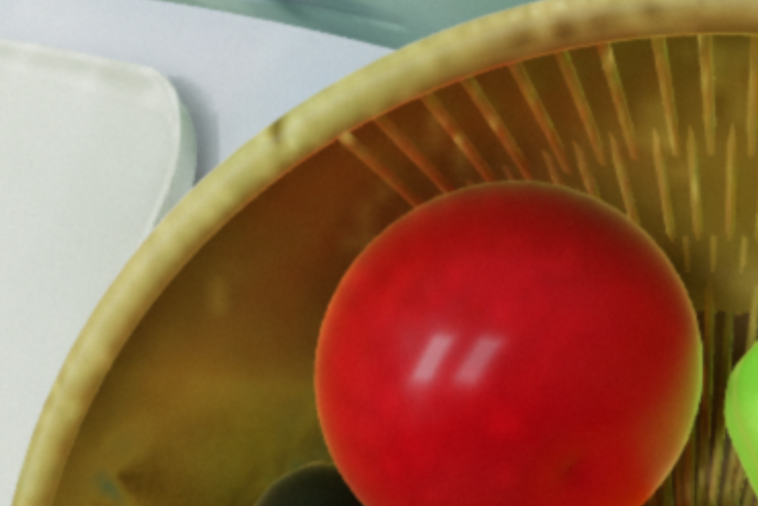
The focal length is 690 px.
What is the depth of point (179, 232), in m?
0.105
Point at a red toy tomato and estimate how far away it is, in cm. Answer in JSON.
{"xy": [537, 320], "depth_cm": 9.8}
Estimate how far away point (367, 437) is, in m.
0.103
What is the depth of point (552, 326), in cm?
9.8
